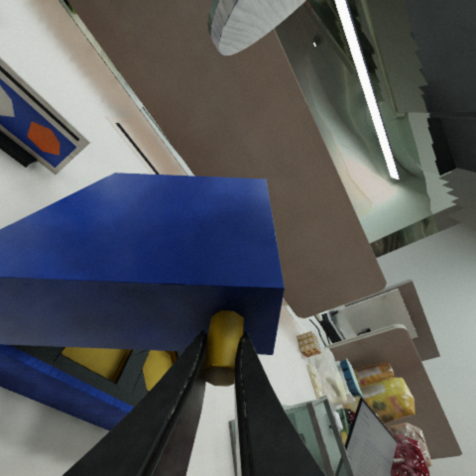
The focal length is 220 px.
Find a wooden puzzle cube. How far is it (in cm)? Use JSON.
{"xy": [308, 341], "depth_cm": 72.6}
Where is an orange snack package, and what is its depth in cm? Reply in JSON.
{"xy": [366, 379], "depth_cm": 83.0}
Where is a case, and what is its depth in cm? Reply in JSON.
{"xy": [156, 248], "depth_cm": 12.0}
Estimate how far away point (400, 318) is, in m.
1.09
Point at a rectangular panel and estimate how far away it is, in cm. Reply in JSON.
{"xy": [33, 133], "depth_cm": 22.7}
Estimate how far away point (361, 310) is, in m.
1.08
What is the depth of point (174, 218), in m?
0.15
